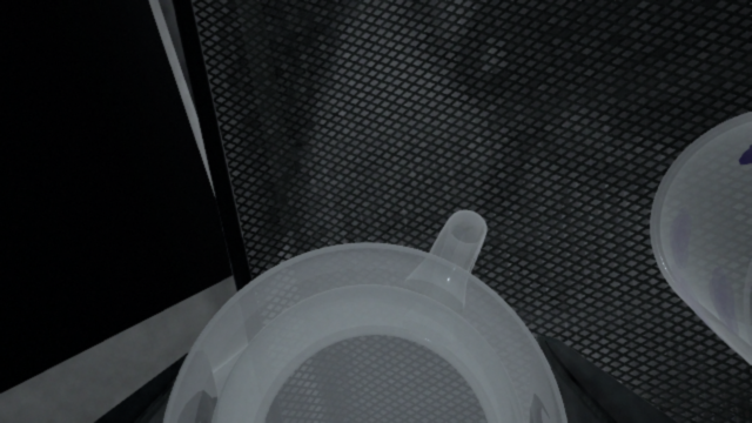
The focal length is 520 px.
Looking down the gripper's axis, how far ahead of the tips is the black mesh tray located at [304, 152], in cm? It's 12.6 centimeters.
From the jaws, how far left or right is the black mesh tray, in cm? Roughly 2.5 centimeters to the left for the black mesh tray.
